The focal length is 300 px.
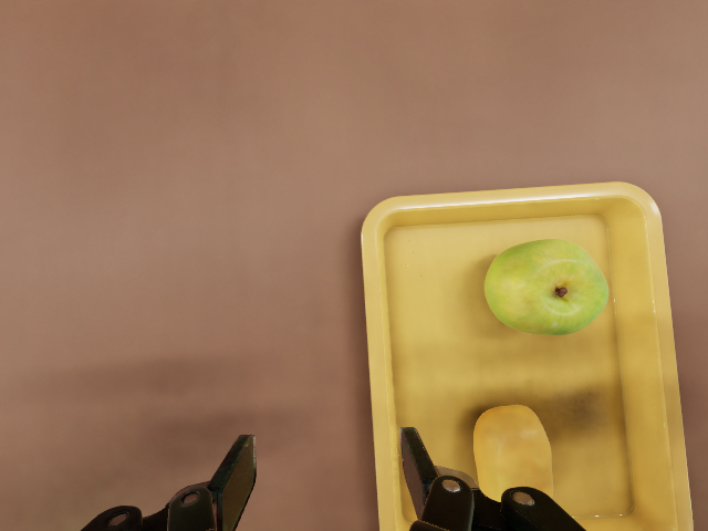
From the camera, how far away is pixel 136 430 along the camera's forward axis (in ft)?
0.94

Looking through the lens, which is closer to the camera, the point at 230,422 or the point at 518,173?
the point at 230,422

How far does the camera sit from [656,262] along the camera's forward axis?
0.28 metres

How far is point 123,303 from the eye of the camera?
11.45 inches

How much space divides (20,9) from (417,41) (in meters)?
0.42

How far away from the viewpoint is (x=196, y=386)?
292 mm

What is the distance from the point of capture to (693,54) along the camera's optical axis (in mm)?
330

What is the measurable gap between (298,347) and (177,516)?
0.22 meters

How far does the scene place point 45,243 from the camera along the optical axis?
11.37 inches

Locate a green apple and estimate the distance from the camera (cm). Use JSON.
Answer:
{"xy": [566, 302], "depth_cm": 24.3}

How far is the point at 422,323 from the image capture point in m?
0.30

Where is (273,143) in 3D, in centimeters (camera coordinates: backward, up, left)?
(-30.5, 12.6, 8.4)

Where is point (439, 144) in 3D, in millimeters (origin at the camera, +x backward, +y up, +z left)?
(-313, 123, -85)

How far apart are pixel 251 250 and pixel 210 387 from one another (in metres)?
0.14

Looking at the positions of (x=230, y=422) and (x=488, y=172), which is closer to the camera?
(x=230, y=422)

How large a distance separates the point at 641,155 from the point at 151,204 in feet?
1.64

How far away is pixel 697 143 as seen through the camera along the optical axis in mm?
327

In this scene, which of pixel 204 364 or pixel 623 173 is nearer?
pixel 204 364
